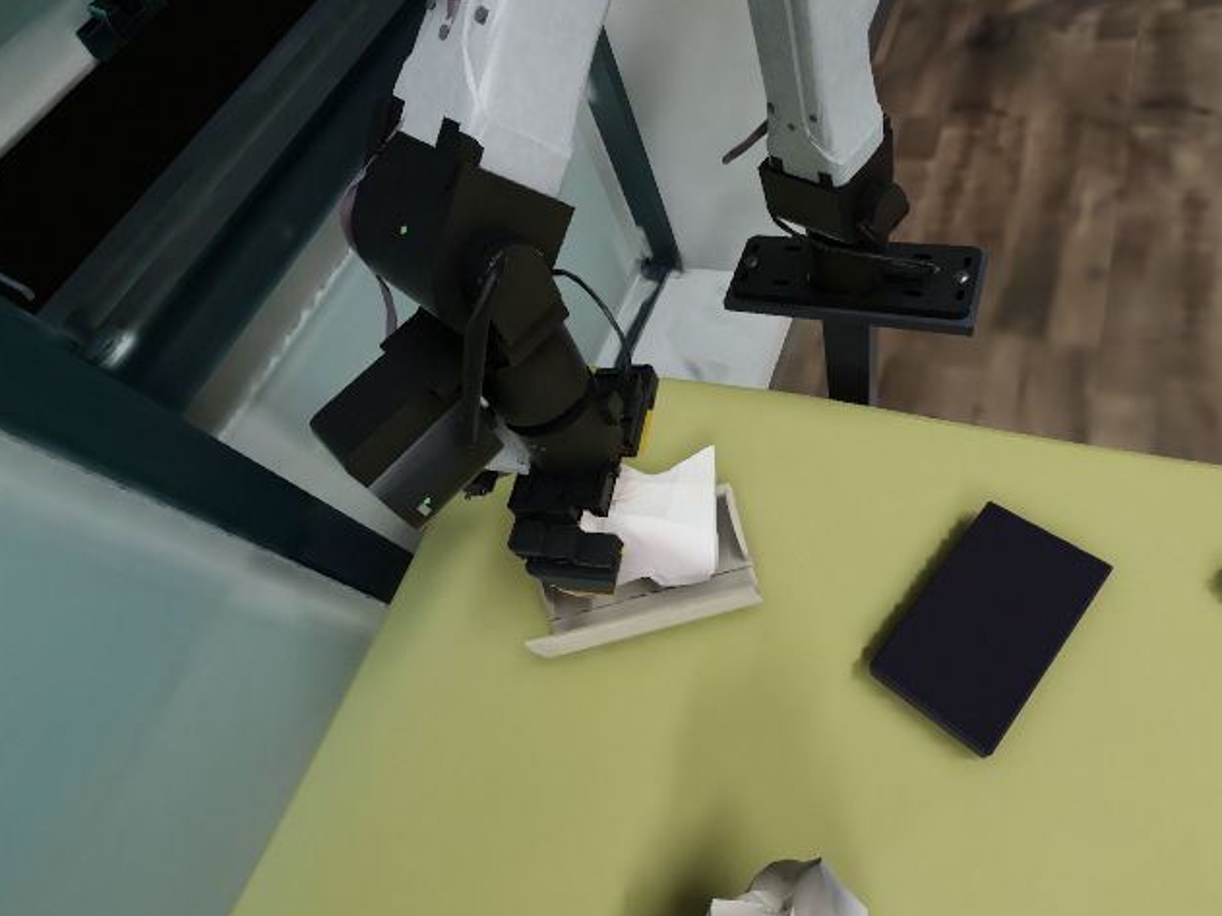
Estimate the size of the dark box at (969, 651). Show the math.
Actual span ≈ 14.1 cm
Endpoints: (926, 716), (1049, 532)
Span in pixels = √((1049 - 926)² + (716 - 532)²) = 221 px
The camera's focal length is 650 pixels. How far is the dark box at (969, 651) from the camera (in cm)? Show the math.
Depth = focal length · actual span / span in pixels = 650 · 14.1 / 221 = 41.5 cm
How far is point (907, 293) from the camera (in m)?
0.54
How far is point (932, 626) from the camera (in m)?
0.41
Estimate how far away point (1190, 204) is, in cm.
136.4
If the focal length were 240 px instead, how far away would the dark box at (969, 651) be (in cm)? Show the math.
Depth = focal length · actual span / span in pixels = 240 · 14.1 / 221 = 15.3 cm
